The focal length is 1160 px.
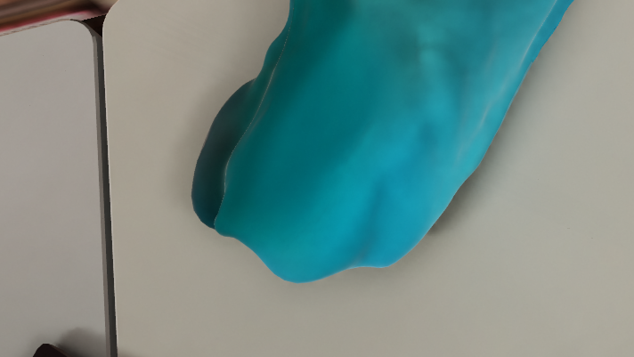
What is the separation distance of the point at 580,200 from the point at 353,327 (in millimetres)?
96

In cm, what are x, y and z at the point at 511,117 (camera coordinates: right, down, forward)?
(7.4, -2.3, 43.8)

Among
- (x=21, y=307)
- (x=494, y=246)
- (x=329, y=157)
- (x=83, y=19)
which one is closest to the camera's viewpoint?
(x=329, y=157)

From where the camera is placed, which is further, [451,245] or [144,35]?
[144,35]

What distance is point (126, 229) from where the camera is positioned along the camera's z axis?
0.473 m

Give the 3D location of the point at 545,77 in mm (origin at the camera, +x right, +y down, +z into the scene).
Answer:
(87, -38, 438)

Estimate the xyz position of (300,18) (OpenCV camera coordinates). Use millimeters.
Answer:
(-6, -58, 422)

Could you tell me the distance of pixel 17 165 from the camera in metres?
0.502

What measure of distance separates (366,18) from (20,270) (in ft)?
0.624

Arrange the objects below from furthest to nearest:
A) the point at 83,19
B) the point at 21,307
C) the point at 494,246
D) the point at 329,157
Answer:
the point at 83,19 → the point at 21,307 → the point at 494,246 → the point at 329,157

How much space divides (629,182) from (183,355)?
180mm

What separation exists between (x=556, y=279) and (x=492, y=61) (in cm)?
8.2

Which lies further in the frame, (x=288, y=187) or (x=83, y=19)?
(x=83, y=19)

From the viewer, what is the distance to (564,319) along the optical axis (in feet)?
1.344

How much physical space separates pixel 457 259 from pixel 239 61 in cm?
12.6

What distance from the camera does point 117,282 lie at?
46.7 centimetres

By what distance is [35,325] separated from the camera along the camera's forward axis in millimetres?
476

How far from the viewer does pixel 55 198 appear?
491mm

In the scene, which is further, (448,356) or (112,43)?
(112,43)

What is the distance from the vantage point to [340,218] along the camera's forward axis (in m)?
0.381

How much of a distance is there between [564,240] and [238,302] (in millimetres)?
127

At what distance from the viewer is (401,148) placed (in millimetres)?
381

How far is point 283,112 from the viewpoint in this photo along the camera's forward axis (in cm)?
40.8
